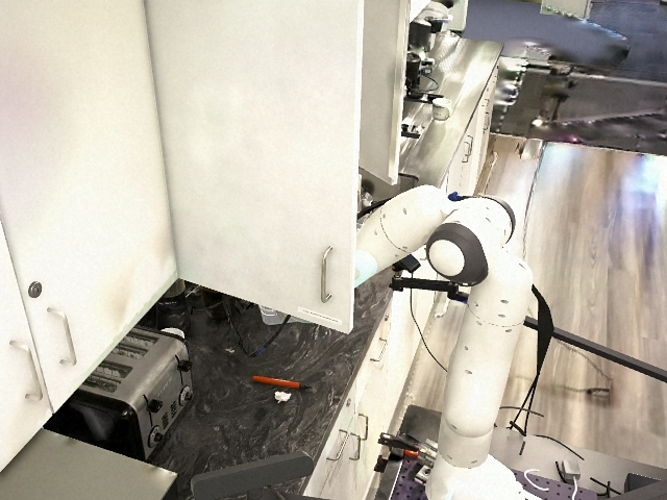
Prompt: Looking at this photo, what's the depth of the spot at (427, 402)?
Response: 304 centimetres.

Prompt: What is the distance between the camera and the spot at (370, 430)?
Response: 237 centimetres.

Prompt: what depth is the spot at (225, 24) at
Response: 111 centimetres.

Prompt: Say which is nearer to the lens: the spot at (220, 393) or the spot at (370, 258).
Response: The spot at (370, 258).

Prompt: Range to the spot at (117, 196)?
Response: 119 centimetres.

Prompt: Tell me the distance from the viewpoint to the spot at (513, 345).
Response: 135 centimetres.

